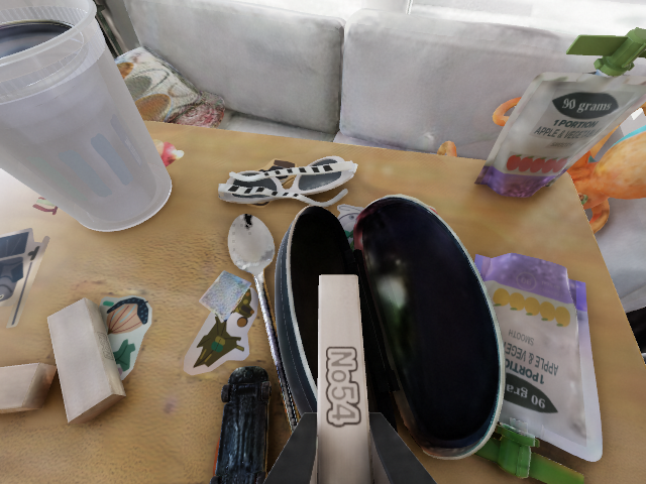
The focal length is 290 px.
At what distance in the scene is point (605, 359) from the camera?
18.9cm

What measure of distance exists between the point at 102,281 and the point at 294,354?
0.602 ft

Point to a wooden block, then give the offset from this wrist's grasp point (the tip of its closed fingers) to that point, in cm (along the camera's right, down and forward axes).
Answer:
(337, 430), offset (0.0, -0.5, -0.8)

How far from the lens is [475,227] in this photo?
249mm

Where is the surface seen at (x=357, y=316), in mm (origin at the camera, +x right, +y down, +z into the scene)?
(12, 25, 95)

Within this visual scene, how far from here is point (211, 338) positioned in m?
0.199

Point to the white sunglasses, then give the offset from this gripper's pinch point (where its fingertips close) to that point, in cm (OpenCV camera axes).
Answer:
(312,179), offset (-1.4, -11.4, 18.7)

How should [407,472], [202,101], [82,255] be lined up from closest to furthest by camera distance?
[407,472] < [82,255] < [202,101]

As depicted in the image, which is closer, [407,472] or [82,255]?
[407,472]

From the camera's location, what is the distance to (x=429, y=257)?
20.3 centimetres

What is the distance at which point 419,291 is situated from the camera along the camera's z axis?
0.659ft

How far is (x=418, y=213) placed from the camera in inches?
8.11

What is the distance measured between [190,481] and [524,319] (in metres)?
0.217

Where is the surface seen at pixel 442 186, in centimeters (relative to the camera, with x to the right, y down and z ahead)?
(11.6, -5.4, 27.7)

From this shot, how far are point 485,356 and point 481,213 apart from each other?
0.143 m

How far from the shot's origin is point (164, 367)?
18.9 centimetres

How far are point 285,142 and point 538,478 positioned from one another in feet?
1.070

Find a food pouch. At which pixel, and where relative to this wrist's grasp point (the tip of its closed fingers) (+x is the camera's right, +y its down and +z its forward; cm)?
(540, 126), offset (15.8, -14.1, 12.8)

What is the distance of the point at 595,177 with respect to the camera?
0.693 metres

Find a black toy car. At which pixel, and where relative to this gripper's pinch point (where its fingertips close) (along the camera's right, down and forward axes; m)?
(238, 395), offset (-0.052, 0.033, 0.079)

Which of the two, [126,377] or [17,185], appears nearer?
[126,377]
